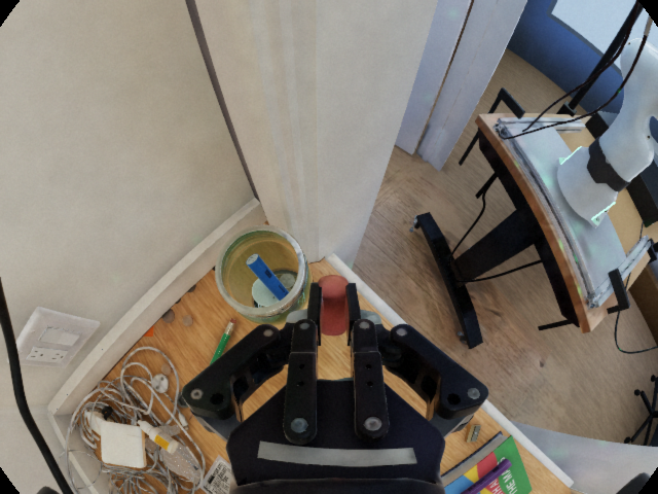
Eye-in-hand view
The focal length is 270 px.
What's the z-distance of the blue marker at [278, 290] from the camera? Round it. Around 13 in.
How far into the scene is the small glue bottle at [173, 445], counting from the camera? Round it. It's 11 in away.
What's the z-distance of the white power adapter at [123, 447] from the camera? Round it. About 10 in.
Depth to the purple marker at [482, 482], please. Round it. That's 10 in.
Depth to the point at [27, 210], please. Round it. 5 in, roughly.
